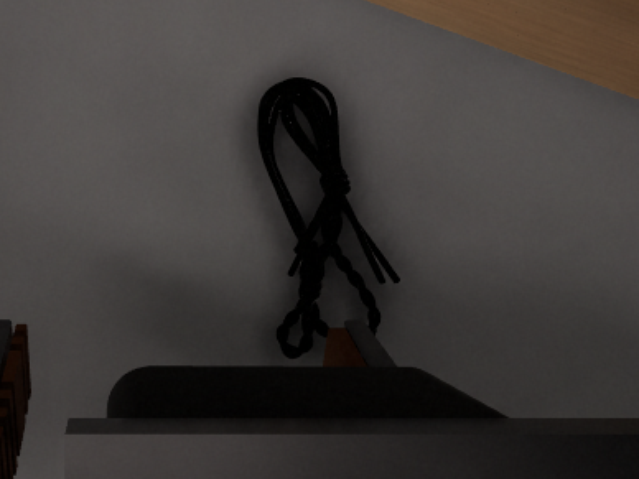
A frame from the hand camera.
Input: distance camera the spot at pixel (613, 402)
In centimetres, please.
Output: 18.8cm
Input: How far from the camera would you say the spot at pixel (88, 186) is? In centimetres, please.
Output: 16.0cm
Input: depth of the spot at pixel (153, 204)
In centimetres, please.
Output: 16.4cm
